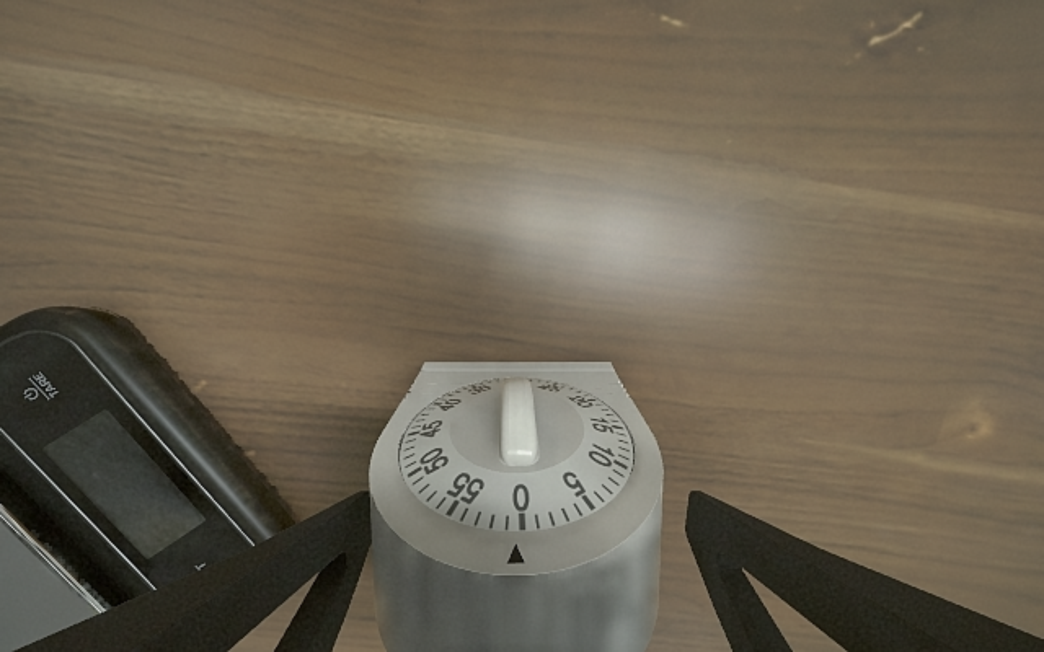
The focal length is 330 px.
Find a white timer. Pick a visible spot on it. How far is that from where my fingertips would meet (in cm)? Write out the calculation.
Where the fingertips would meet: pixel (530, 509), depth ≈ 9.4 cm
White timer: pixel (496, 493), depth ≈ 7.1 cm
Ahead = object depth − fingertip depth = 7.1 − 9.4 = -2.3 cm
Right of the fingertips ≈ -0.8 cm
Down from the fingertips ≈ -1.6 cm
Total distance = √(ahead² + right² + down²) = √((-2.3)² + (-0.8)² + (-1.6)²) = 2.9 cm
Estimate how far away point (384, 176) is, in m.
0.129
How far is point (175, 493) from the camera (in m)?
0.130
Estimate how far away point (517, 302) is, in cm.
13.7
